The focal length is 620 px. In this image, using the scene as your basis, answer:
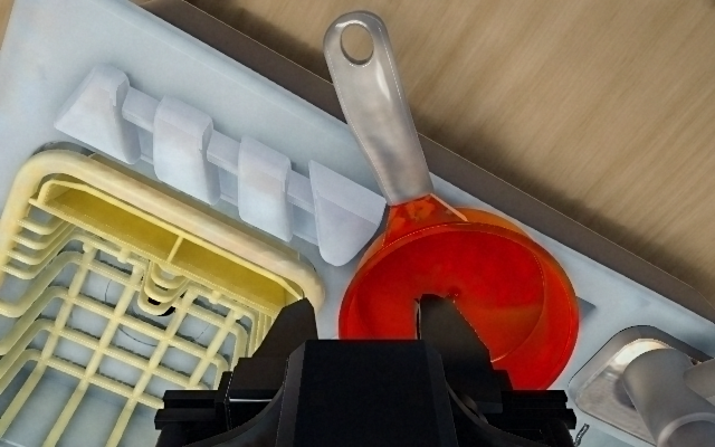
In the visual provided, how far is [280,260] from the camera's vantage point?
25.5cm

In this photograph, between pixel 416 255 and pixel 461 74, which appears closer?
pixel 416 255

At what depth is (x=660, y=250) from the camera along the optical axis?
0.35 meters

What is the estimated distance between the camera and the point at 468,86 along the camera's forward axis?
310mm

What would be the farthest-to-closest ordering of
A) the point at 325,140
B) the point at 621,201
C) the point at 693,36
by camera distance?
the point at 621,201 → the point at 693,36 → the point at 325,140

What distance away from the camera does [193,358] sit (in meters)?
0.35

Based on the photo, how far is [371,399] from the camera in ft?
0.34

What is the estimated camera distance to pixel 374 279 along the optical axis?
0.855 feet

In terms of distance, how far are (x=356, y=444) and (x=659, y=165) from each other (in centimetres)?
29.1

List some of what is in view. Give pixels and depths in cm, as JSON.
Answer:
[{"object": "yellow dish rack", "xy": [171, 240], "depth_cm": 27.2}]

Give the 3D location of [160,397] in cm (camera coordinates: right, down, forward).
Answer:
(-11.8, 10.4, 37.0)

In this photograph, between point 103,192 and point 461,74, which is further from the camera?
point 461,74

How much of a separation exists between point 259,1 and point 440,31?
8.7 cm

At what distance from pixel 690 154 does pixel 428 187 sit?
0.19 m

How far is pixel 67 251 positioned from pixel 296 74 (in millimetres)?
150

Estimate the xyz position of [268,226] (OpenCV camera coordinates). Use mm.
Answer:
(-34, 1, 234)

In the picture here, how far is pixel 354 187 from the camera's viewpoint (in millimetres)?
241

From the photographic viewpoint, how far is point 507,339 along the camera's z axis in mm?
270
